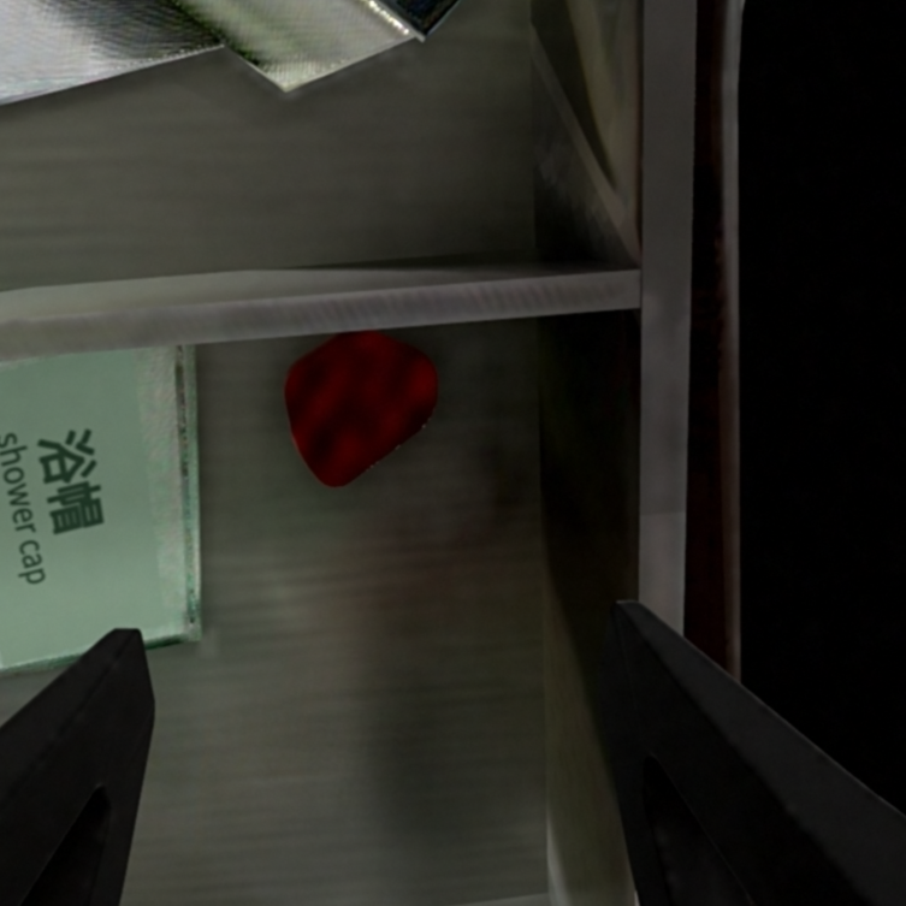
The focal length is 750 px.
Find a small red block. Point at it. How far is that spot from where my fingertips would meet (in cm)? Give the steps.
Where the fingertips would meet: at (376, 656), depth ≈ 8.5 cm
Small red block: at (332, 409), depth ≈ 20.0 cm
Ahead = object depth − fingertip depth = 20.0 − 8.5 = 11.5 cm
Right of the fingertips ≈ -1.2 cm
Down from the fingertips ≈ -2.0 cm
Straight-line distance = √(ahead² + right² + down²) = √(11.5² + (-1.2)² + (-2.0)²) = 11.7 cm
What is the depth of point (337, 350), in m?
0.197
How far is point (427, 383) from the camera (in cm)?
20.2
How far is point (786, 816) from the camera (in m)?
0.048
